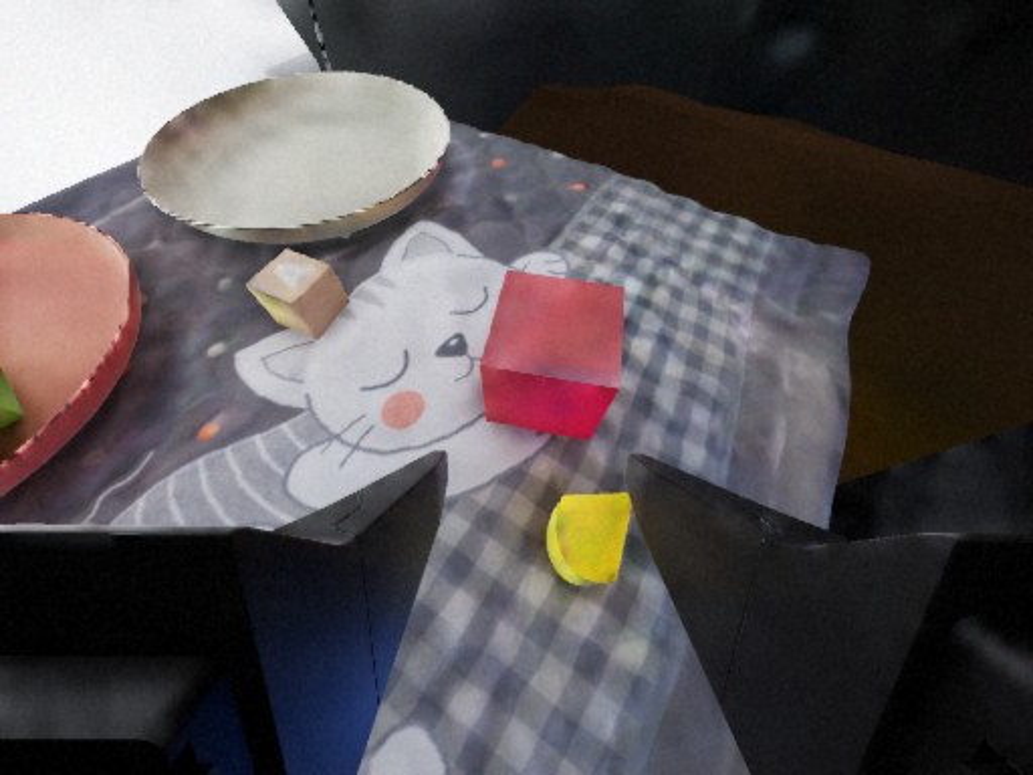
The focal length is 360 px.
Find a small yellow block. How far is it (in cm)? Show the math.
Pixel: (588, 545)
Endpoints: (547, 538), (624, 538)
Apparent size = 624 - 547 = 77 px
Actual size: about 2.7 cm
Depth = focal length * actual size / apparent size = 360 * 2.7 / 77 = 12.6 cm
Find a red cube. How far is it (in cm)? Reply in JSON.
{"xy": [555, 331], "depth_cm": 13.5}
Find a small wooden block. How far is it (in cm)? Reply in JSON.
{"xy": [321, 295], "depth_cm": 18.2}
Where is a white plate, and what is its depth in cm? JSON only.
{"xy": [335, 140], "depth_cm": 28.6}
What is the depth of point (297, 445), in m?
0.163
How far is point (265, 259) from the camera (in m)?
0.221
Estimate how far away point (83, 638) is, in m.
0.036
